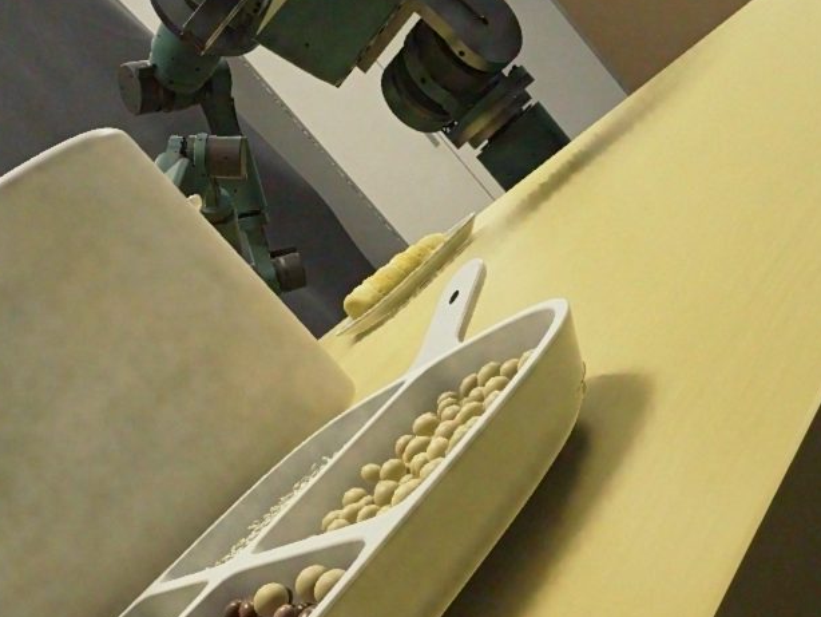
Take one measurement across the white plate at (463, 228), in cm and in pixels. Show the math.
Actual span ≈ 14.8 cm
Opposite edges: (349, 335), (474, 223)
Span in the image = √((474 − 349)² + (335 − 223)²) = 168 px
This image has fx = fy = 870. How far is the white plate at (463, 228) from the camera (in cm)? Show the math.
Depth = focal length × actual span ÷ span in the image = 870 × 14.8 ÷ 168 = 76.6 cm
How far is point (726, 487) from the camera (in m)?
0.117
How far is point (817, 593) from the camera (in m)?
0.106
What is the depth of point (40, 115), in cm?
180.8
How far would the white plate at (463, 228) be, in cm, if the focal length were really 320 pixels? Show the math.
Depth = focal length × actual span ÷ span in the image = 320 × 14.8 ÷ 168 = 28.2 cm
